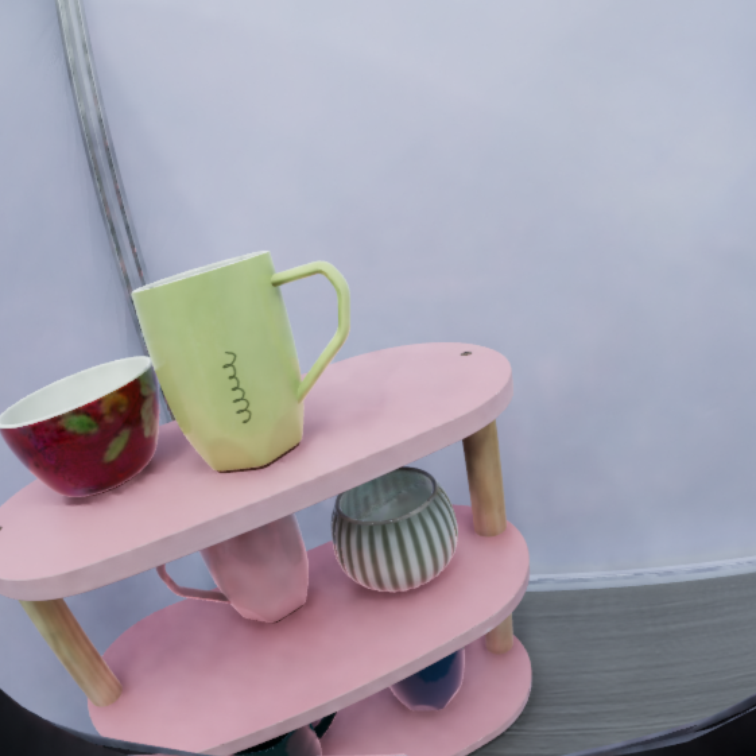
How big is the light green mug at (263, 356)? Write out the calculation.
Real span ≈ 10.8 cm
Edges: (162, 390), (350, 328)
Span in pixels = √((350 − 162)² + (390 − 328)²) = 198 px
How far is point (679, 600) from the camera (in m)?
0.495
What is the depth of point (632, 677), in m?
0.428
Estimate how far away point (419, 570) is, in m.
0.372
